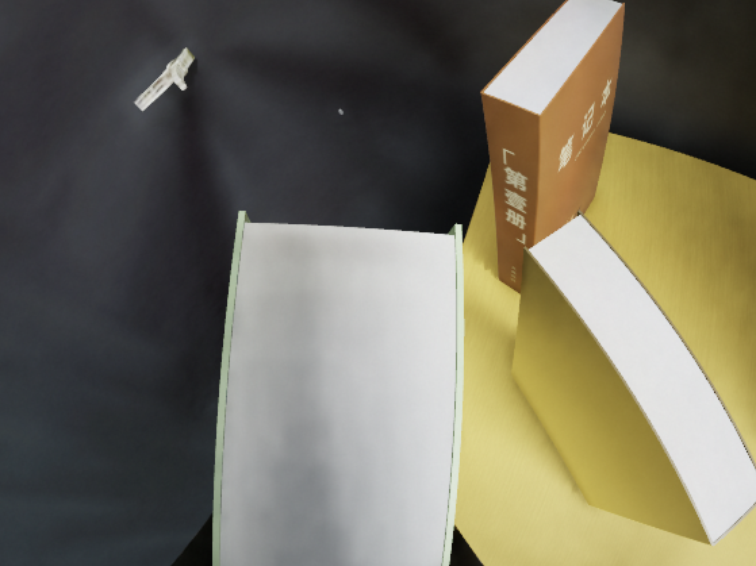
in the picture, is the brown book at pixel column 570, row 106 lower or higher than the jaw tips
higher
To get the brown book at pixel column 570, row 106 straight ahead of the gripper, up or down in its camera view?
up
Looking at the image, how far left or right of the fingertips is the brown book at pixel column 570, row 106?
right: 152 mm
